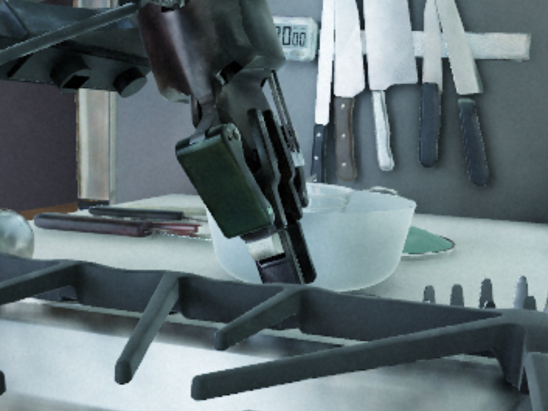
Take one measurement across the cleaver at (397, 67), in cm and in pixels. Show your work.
Actual span ≈ 7.2 cm
Edges: (367, 71), (415, 66)
Span in the image = sqrt((415 - 367)^2 + (71 - 66)^2) = 48 px
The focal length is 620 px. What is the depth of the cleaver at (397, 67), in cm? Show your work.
Distance = focal length * actual span / span in the image = 620 * 7.2 / 48 = 93.0 cm
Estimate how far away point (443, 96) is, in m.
0.933
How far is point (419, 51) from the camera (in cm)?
91.9
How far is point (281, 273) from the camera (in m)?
0.348
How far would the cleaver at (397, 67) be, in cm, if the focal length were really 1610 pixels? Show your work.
Distance = focal length * actual span / span in the image = 1610 * 7.2 / 48 = 241.5 cm
